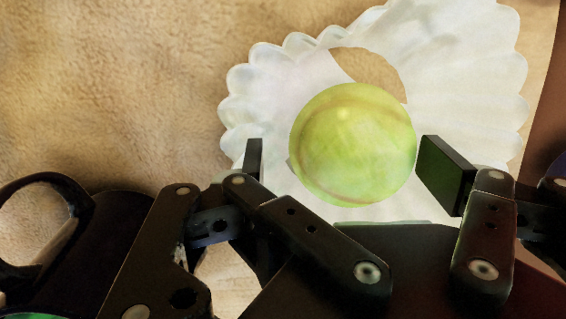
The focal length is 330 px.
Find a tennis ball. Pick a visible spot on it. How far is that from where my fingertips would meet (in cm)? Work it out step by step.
Where the fingertips would meet: at (336, 146), depth ≈ 17.1 cm
Tennis ball: at (338, 134), depth ≈ 14.5 cm
Ahead = object depth − fingertip depth = 14.5 − 17.1 = -2.6 cm
Right of the fingertips ≈ -0.4 cm
Down from the fingertips ≈ -0.5 cm
Straight-line distance = √(ahead² + right² + down²) = √((-2.6)² + (-0.4)² + (-0.5)²) = 2.7 cm
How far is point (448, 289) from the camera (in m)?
0.075
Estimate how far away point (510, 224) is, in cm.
8.6
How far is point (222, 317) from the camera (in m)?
0.283
